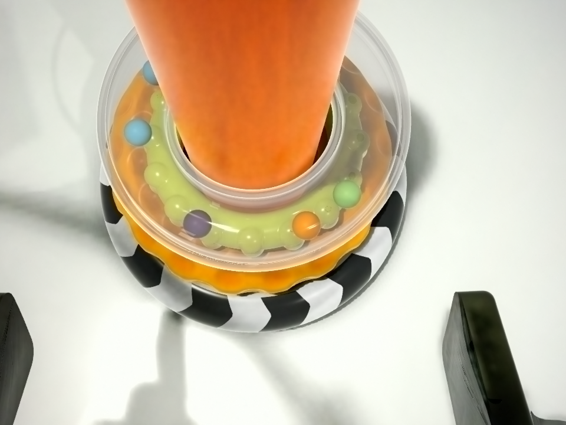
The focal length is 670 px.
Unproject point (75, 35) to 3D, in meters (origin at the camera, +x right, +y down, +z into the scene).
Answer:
(-0.082, -0.070, 0.262)

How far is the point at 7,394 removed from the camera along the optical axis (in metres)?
0.127

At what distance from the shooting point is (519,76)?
0.842 feet

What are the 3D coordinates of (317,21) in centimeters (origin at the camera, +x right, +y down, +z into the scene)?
(0.5, -2.6, 9.2)

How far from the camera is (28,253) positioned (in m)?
0.243

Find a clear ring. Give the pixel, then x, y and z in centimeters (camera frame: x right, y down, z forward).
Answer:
(212, 221), at (-1.7, 0.2, 16.0)

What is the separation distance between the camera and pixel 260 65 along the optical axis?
0.323 ft

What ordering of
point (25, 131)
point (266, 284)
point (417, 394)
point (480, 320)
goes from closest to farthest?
point (480, 320)
point (266, 284)
point (417, 394)
point (25, 131)

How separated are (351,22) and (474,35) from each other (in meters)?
0.170

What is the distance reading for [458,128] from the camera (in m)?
0.252

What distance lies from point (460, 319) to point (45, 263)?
168mm

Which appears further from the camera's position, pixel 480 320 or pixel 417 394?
pixel 417 394

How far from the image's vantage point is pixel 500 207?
24.5 cm

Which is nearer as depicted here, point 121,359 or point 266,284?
point 266,284

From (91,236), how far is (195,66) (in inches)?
6.17

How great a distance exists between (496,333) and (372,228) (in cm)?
10.2

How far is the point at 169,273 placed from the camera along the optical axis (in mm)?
215

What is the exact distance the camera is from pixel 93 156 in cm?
25.1
